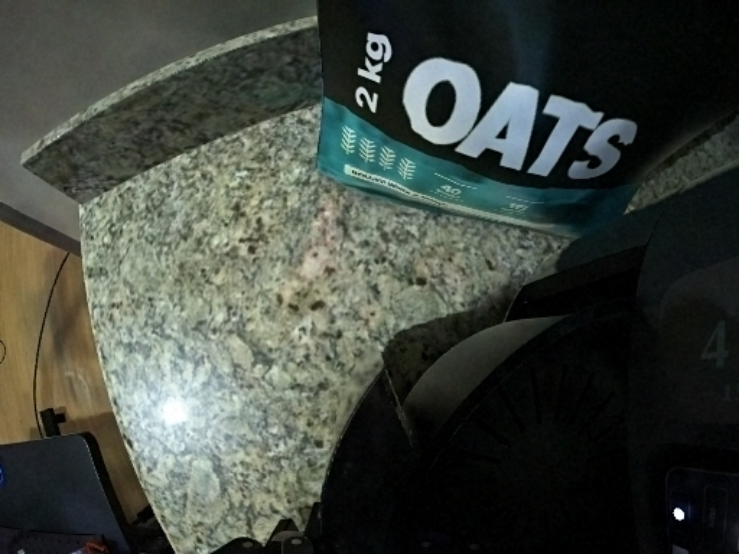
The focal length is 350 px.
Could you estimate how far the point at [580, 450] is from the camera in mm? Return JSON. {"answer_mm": 192}
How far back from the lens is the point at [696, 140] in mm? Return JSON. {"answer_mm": 214}
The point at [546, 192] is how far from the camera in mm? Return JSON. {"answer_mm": 209}
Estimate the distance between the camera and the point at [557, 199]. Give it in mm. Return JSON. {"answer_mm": 222}
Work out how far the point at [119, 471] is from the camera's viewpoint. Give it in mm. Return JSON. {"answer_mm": 1014}
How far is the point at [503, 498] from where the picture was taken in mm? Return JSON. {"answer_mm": 188}
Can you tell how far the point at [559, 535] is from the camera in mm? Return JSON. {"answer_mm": 182}
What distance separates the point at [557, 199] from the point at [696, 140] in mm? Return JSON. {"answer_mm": 194}
